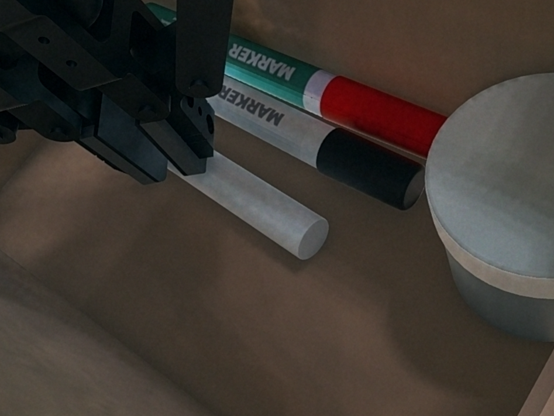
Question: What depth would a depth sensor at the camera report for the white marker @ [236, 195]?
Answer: 20.5 centimeters.

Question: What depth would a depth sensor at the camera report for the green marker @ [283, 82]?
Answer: 22.1 centimeters.

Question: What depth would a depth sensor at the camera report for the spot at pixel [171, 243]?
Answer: 22.3 centimeters.

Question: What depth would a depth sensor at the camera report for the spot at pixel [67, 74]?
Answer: 14.9 centimeters.

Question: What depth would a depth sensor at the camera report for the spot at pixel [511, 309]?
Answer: 15.3 centimeters.

